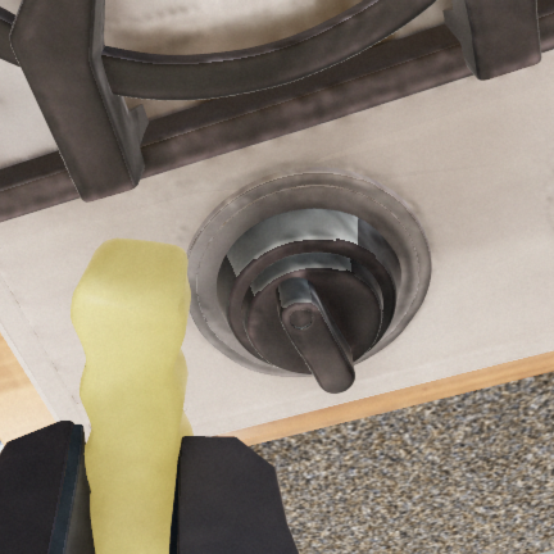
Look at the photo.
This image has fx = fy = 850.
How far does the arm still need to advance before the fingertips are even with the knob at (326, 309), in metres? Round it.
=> 0.04 m
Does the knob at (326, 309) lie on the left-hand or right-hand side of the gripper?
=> Right
